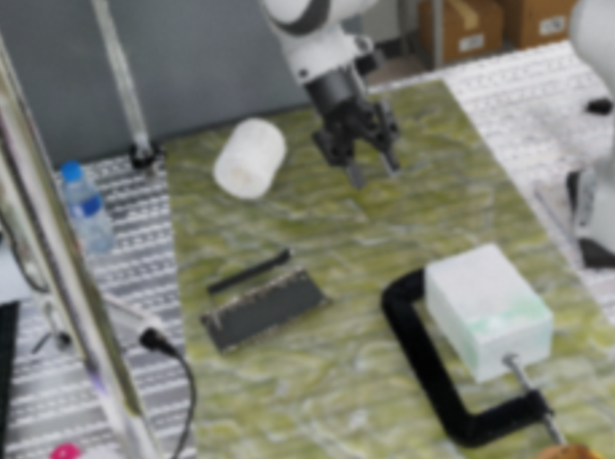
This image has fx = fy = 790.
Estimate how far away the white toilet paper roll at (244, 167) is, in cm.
145.2
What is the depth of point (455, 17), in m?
2.848
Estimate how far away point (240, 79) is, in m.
1.579
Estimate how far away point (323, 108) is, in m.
1.097
